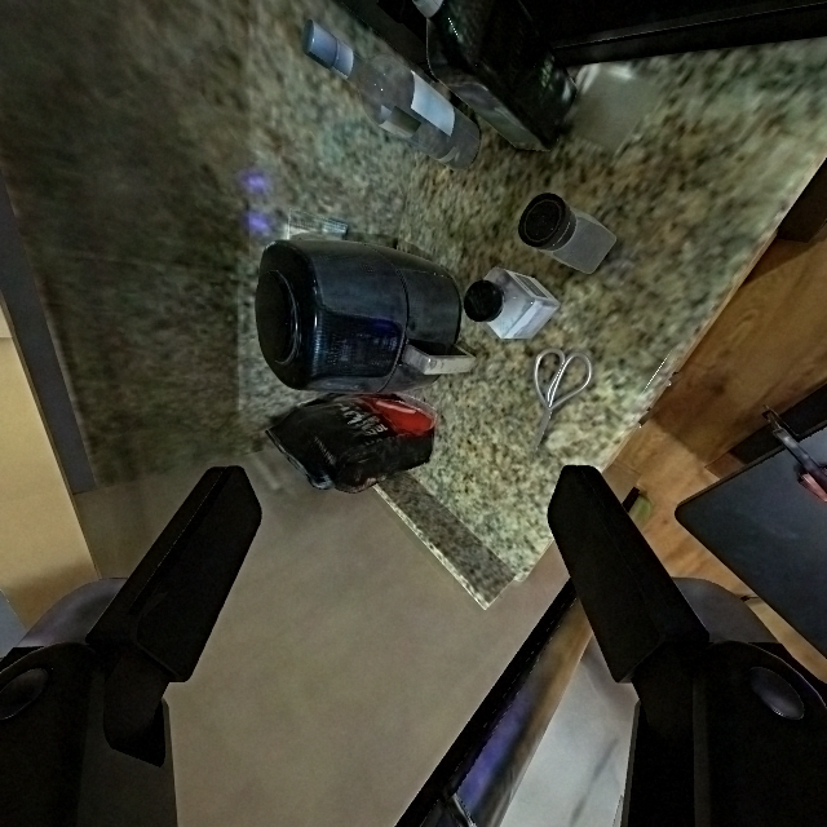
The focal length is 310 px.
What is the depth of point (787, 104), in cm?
31.7
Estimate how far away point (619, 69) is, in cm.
40.5
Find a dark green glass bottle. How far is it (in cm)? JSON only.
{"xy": [504, 56], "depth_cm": 34.2}
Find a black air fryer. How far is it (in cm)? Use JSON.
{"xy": [374, 315], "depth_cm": 47.7}
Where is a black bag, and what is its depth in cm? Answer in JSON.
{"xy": [336, 432], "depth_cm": 66.2}
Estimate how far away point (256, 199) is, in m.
0.522
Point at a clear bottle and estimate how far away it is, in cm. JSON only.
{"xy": [392, 87], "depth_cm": 41.7}
